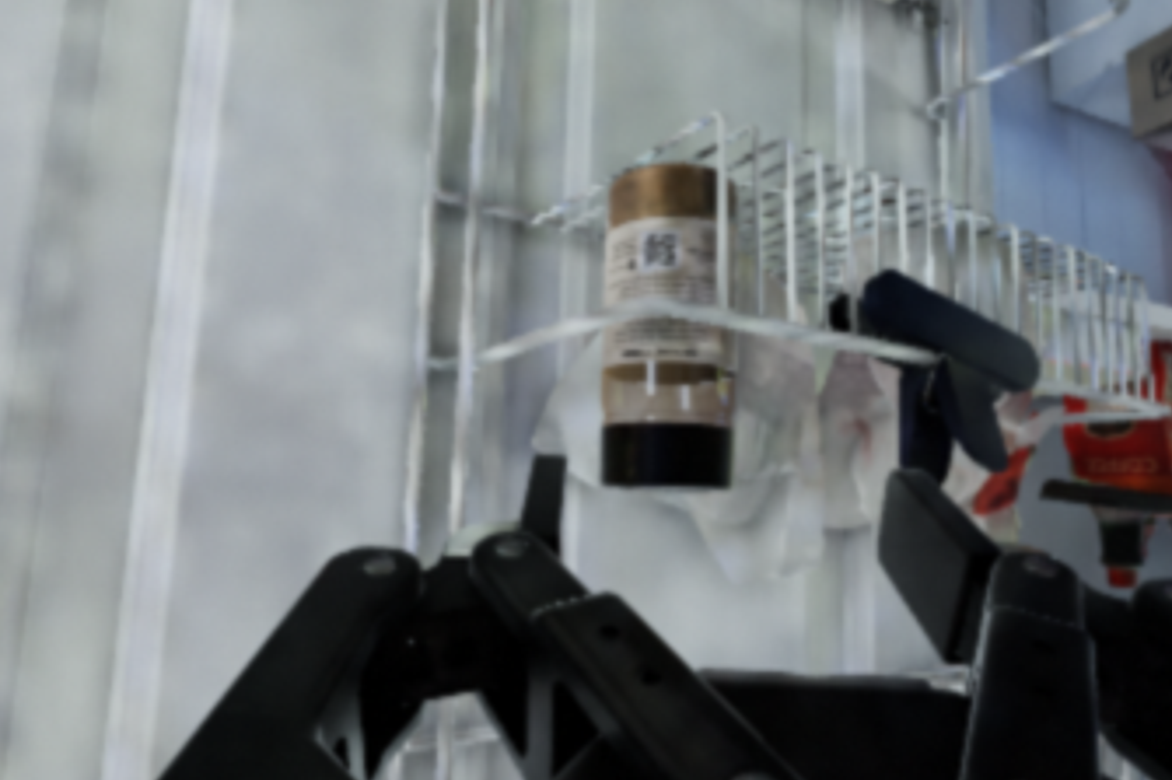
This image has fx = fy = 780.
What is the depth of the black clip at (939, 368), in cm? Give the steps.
True size ~ 5.4 cm
Edges: (899, 450), (970, 308)
Size in the image = sqrt((970 - 899)**2 + (450 - 308)**2) = 159 px
Distance from the camera = focal length * true size / size in the image = 780 * 5.4 / 159 = 26.5 cm
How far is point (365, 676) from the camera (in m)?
0.11
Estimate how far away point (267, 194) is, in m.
0.27
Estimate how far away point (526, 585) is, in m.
0.11
